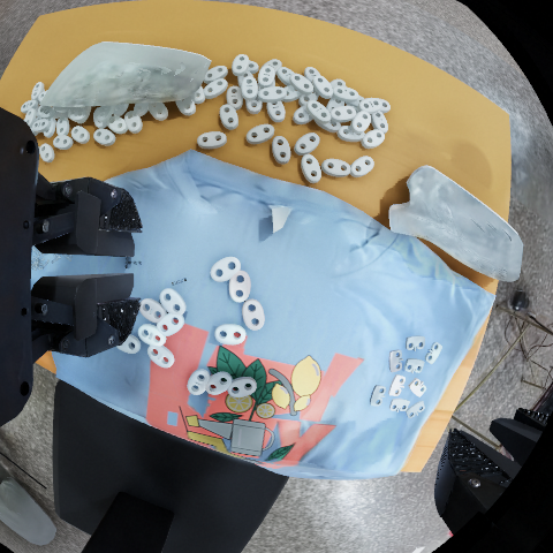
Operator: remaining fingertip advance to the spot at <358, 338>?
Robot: 0.9 inches.
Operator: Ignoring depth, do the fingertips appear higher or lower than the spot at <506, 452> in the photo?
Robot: Higher.
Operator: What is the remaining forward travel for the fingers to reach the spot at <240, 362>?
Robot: 0.9 inches.
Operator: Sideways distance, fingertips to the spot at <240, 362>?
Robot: Right: 3.0 inches.
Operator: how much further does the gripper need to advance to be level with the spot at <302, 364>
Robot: 0.9 inches.
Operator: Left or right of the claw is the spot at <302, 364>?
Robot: Right.
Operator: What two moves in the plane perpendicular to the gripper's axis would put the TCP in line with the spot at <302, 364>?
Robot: Right: 4.8 inches, down: 3.0 inches.
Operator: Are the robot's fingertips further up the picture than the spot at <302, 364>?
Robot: Yes.
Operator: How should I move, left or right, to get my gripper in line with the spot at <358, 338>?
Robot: Right.
